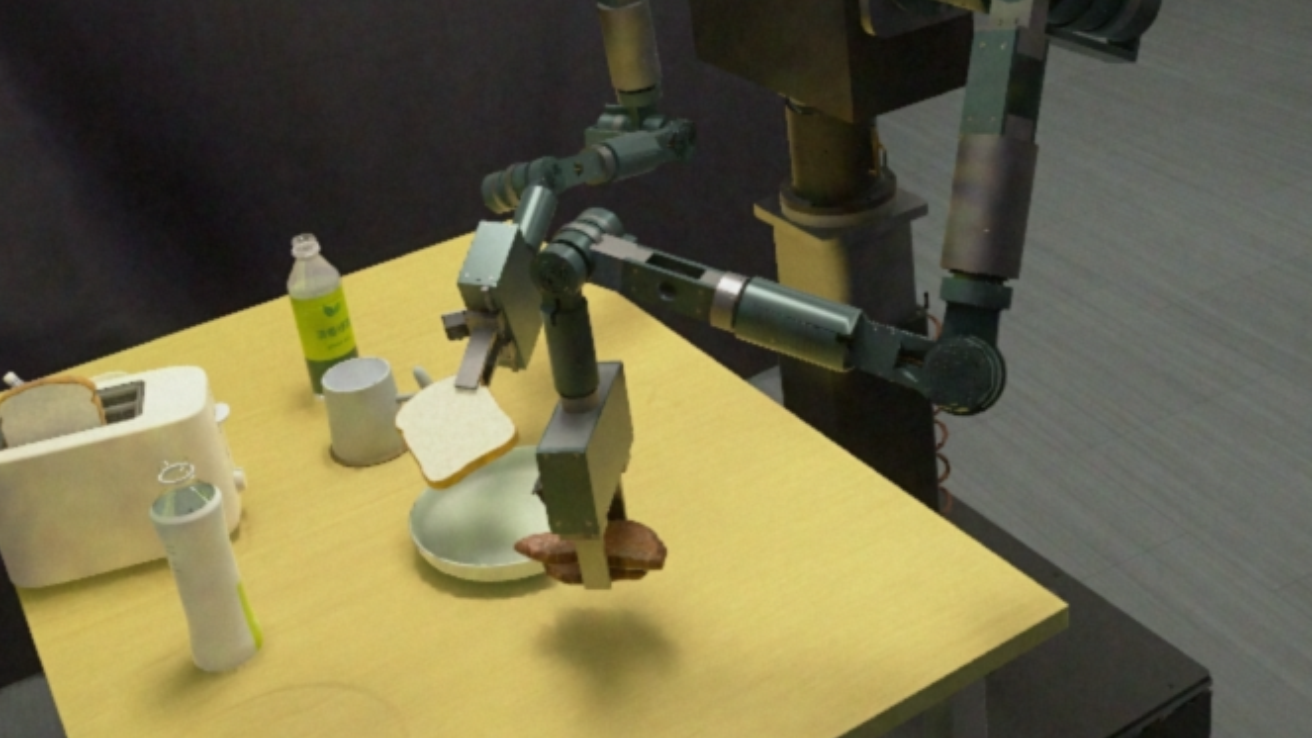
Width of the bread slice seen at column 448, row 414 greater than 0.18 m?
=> no
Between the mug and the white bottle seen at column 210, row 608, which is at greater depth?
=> the mug
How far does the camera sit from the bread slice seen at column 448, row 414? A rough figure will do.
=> 1.5 m
